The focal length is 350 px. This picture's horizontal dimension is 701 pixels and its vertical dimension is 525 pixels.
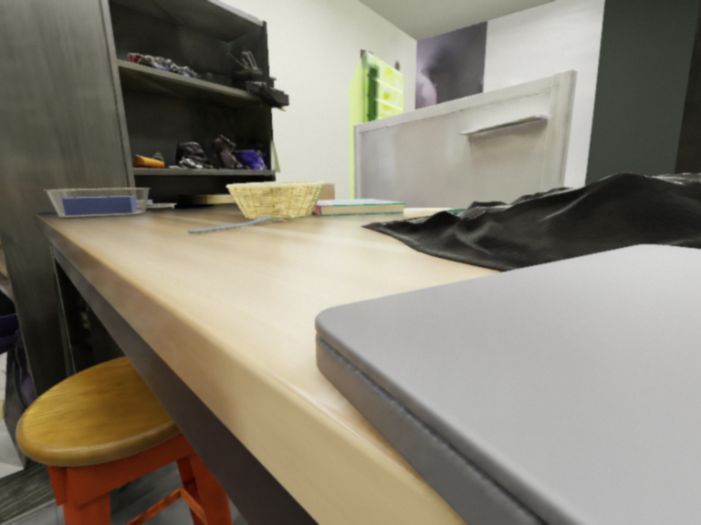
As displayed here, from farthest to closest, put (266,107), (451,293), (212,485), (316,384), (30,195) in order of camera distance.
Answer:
(266,107)
(30,195)
(212,485)
(451,293)
(316,384)

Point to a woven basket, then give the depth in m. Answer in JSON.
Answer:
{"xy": [269, 194], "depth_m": 0.555}

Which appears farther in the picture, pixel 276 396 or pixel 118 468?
pixel 118 468

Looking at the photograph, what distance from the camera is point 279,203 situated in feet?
1.868

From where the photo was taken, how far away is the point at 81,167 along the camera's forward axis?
1.132m

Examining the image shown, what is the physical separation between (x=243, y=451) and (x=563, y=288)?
0.155 meters

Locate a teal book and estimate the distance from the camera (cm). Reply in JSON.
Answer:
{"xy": [333, 209], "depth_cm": 63.9}

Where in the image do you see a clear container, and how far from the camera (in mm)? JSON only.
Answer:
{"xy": [130, 200], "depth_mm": 744}

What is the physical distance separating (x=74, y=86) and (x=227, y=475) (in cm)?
141.7

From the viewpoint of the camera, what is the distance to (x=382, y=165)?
1.832 m

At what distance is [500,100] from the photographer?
1.286m

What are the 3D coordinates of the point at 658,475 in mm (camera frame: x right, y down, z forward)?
(39, 27, 46)

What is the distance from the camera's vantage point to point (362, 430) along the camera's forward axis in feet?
0.254

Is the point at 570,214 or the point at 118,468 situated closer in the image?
the point at 570,214

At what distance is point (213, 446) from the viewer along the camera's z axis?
0.633ft

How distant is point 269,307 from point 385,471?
0.324 ft

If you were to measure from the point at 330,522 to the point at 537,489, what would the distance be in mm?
65

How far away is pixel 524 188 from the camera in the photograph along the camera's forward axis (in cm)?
126.6

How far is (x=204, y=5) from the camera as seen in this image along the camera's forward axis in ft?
4.710

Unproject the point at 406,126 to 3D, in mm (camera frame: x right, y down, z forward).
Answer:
(266, -652, 1664)
